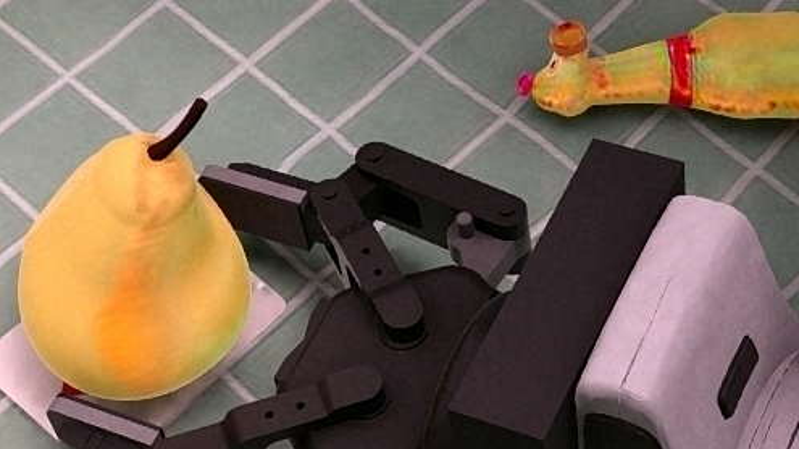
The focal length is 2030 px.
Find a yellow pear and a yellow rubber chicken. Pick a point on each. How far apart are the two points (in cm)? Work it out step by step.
Yellow pear: pixel (92, 297), depth ≈ 57.8 cm
Yellow rubber chicken: pixel (732, 78), depth ≈ 67.7 cm
Gap across the image ≈ 21.9 cm
Depth gap = 67.7 − 57.8 = 9.9 cm
Total distance = √(gap across the image² + depth gap²) = √(21.9² + 9.9²) = 24.0 cm
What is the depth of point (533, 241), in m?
0.672
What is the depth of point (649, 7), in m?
0.722
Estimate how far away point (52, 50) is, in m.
0.694
